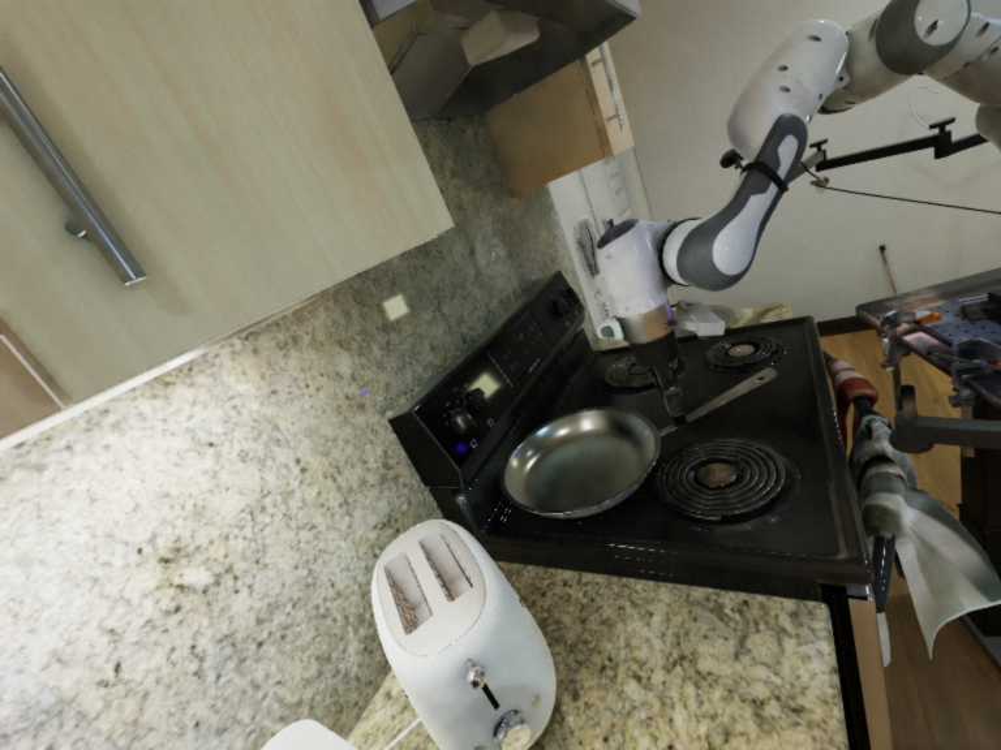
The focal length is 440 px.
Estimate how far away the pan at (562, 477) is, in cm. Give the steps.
True span: about 30.8 cm
Edges: (501, 490), (660, 437)
Span in the image = sqrt((660 - 501)^2 + (490 - 437)^2) = 168 px
Depth = focal length * true span / span in the image = 440 * 30.8 / 168 = 80.7 cm
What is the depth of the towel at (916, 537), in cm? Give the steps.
True span: about 28.3 cm
Edges: (871, 462), (963, 614)
Span in the image = sqrt((963 - 871)^2 + (614 - 462)^2) = 178 px
Depth = focal length * true span / span in the image = 440 * 28.3 / 178 = 70.0 cm
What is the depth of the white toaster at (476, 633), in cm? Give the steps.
True span: about 17.1 cm
Edges: (399, 681), (523, 604)
Span in the image = sqrt((523 - 399)^2 + (681 - 604)^2) = 146 px
Depth = focal length * true span / span in the image = 440 * 17.1 / 146 = 51.5 cm
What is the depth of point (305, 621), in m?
0.617
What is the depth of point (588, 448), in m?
0.924
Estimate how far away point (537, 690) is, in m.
0.527
